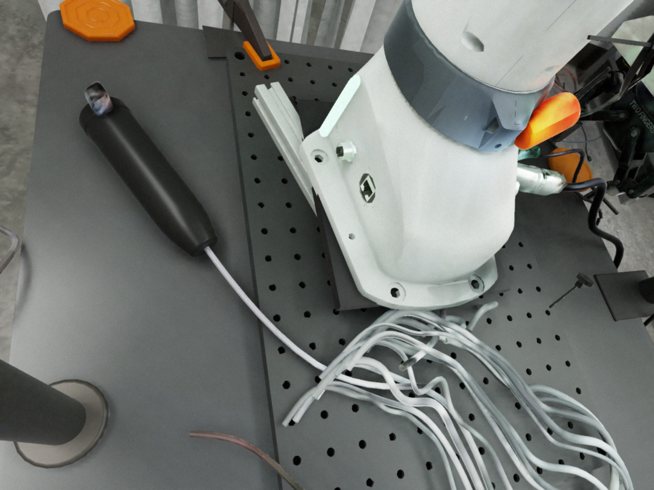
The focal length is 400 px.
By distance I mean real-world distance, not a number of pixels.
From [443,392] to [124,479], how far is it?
242 millimetres

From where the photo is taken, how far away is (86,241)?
312 millimetres

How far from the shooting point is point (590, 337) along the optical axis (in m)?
0.429

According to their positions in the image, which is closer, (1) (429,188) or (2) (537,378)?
(1) (429,188)

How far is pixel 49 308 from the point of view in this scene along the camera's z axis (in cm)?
28.5

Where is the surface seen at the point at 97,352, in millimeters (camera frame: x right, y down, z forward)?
(-161, 76, 283)

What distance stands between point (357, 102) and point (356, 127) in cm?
1.8

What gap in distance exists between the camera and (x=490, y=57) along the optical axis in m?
0.231

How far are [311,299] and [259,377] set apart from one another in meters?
0.073

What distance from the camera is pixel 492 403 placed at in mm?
313

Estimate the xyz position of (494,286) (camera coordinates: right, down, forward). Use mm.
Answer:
(151, 38, 363)

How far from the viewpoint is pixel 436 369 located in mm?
343

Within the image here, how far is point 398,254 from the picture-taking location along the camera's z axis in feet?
0.974

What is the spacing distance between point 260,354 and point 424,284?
0.469 feet

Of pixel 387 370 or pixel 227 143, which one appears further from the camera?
pixel 227 143

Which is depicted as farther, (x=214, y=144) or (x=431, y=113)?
(x=214, y=144)

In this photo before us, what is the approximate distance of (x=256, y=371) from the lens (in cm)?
31.0
